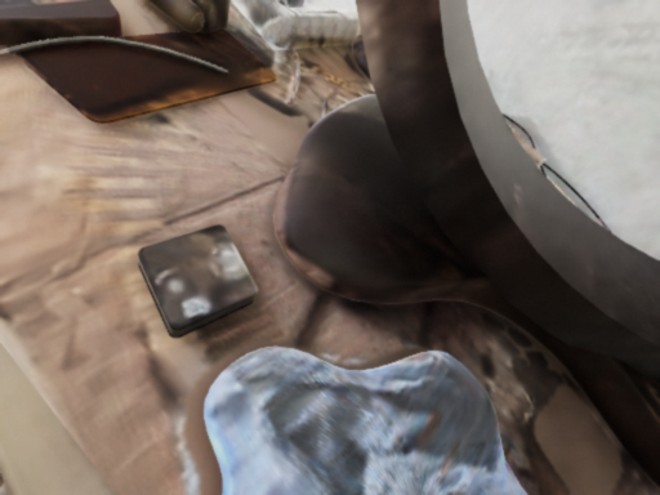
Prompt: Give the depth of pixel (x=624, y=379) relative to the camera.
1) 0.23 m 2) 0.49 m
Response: 1

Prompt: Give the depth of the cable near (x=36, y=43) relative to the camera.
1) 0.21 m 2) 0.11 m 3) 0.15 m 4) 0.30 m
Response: 1

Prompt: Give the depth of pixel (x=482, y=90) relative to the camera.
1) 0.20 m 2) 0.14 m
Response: 1

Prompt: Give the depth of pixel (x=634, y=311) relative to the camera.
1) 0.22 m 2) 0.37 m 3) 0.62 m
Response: 1

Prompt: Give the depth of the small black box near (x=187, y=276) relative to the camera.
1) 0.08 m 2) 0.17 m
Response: 2

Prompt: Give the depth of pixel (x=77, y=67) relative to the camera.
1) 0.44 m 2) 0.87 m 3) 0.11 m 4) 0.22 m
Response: 4

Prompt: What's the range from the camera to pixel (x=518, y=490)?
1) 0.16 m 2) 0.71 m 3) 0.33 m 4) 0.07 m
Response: 1

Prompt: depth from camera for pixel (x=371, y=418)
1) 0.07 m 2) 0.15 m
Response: 2

